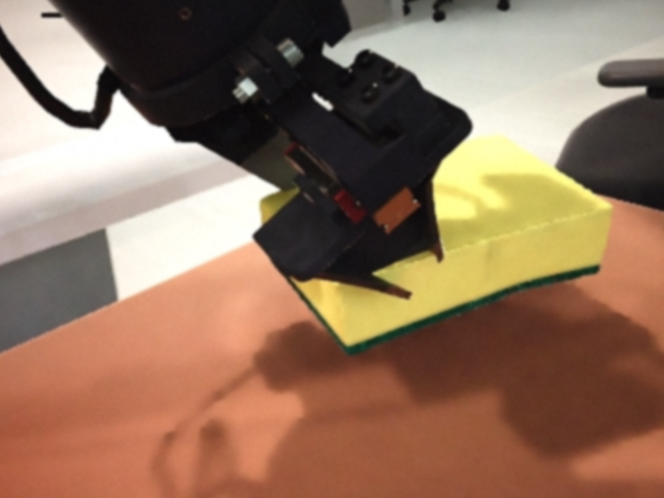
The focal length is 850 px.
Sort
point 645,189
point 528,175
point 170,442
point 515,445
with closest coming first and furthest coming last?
point 515,445 → point 170,442 → point 528,175 → point 645,189

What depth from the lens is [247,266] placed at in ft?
1.339

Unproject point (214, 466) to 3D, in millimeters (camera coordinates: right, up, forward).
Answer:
(-38, -70, 274)

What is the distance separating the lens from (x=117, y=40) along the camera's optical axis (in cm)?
21.2

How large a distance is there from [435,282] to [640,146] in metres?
0.984

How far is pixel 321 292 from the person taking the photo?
276 mm

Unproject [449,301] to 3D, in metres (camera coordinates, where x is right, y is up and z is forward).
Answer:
(0.039, -0.018, 0.280)

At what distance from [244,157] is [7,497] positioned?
0.451 ft

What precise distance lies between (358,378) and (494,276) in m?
0.063

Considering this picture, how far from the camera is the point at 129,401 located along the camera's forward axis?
1.040 ft

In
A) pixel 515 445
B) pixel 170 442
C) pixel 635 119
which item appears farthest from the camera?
pixel 635 119

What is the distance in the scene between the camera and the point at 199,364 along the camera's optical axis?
0.333 metres

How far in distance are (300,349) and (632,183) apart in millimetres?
811

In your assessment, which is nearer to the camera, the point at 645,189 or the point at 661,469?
the point at 661,469

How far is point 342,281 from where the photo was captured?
0.777 feet

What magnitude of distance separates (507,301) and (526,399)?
6.7 centimetres

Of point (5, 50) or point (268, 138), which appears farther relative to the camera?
point (268, 138)

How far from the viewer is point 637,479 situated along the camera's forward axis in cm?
23.8

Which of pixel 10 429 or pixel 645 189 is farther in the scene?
pixel 645 189

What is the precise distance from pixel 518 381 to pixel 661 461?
5.8 centimetres

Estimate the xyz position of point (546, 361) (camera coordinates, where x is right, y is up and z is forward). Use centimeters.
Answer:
(7.6, -4.0, 29.8)

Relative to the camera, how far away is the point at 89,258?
63.2cm

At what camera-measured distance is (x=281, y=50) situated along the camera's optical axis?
0.207 meters
